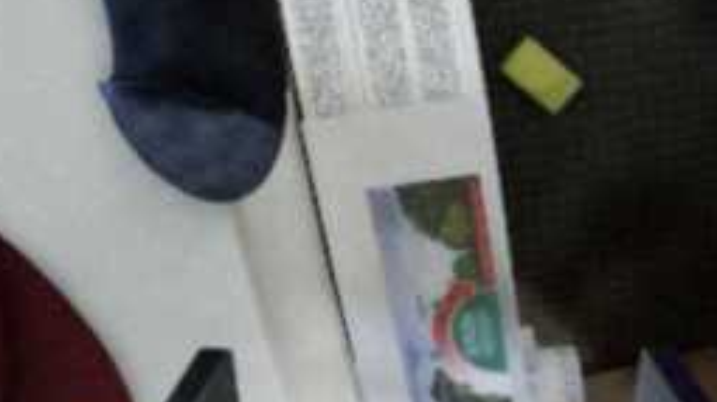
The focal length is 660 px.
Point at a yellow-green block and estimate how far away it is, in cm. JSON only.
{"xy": [549, 77], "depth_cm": 100.2}
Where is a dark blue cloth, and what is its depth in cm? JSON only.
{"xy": [220, 119], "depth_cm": 22.5}
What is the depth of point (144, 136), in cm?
21.8
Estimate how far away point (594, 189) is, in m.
1.06
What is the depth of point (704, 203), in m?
1.06
